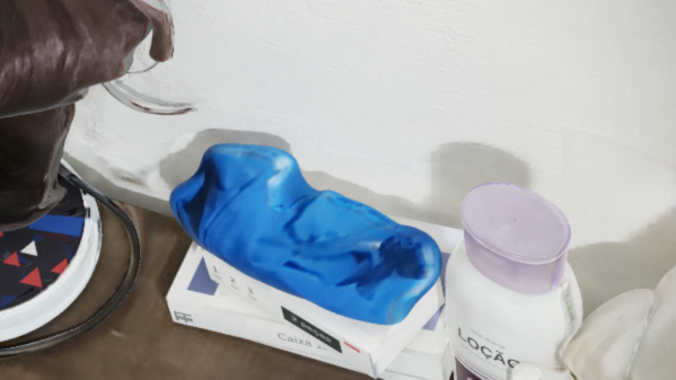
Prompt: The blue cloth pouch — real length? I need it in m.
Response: 0.16

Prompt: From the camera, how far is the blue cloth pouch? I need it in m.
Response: 1.36

